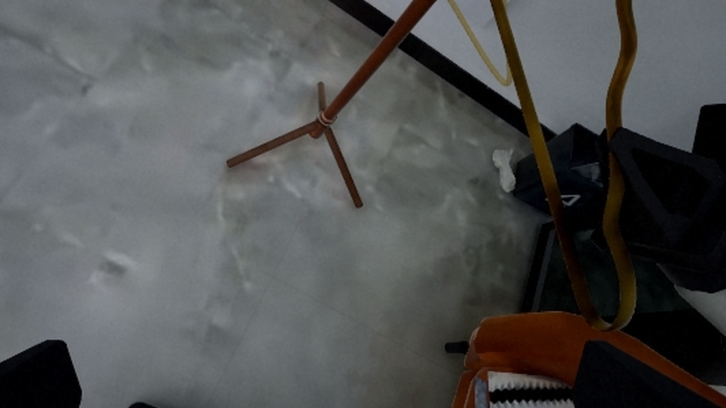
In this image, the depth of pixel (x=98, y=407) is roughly 1.07 meters.
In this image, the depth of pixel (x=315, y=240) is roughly 1.38 meters.
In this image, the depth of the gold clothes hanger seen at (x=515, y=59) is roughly 0.39 meters.
